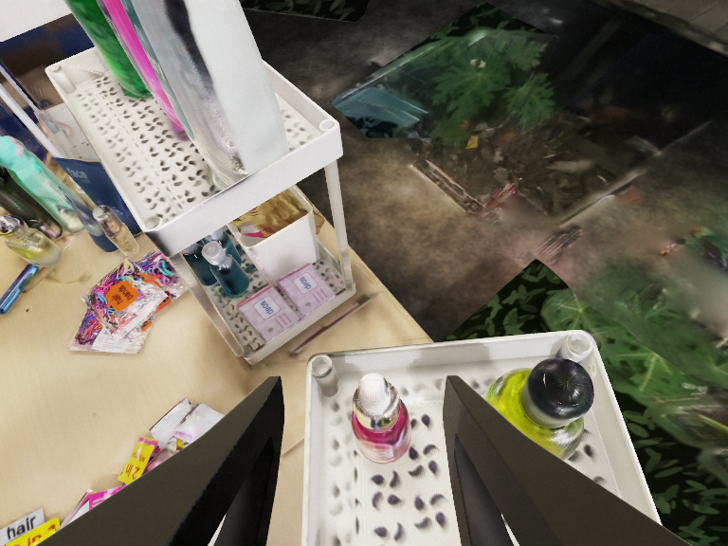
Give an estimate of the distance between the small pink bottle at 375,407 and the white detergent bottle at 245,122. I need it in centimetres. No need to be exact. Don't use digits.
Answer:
twenty-one centimetres
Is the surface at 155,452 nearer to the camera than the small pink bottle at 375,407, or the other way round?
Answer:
the small pink bottle at 375,407
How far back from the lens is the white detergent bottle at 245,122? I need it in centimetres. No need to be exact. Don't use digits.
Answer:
thirty centimetres
